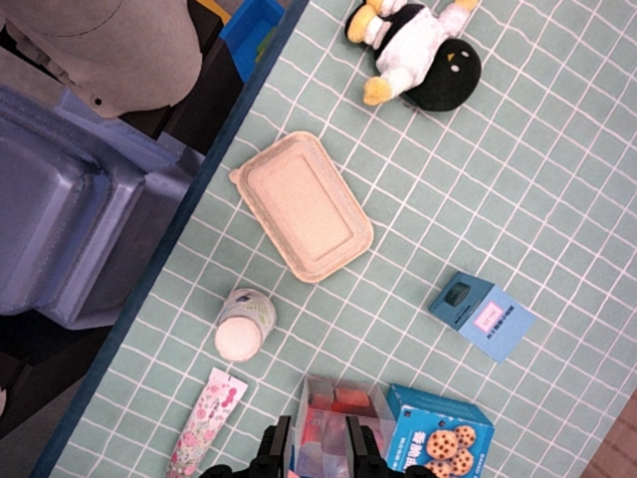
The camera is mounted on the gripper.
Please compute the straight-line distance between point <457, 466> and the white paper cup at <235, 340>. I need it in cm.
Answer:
Best guess: 33.9 centimetres.
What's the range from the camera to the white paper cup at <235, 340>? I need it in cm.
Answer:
Depth: 35.8 centimetres.
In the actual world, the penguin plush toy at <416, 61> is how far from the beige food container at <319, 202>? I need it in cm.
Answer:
It's about 20.0 centimetres.
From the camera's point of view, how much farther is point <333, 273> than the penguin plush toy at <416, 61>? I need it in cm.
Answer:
Approximately 6.8 centimetres.
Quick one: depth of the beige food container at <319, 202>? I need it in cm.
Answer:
It's roughly 37.4 centimetres from the lens.
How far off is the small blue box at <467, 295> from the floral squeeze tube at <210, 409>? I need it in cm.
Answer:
The distance is about 36.8 centimetres.
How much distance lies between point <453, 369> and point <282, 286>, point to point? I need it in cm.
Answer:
They're about 27.8 centimetres apart.
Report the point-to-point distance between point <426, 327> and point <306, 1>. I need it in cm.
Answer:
roughly 46.7 centimetres
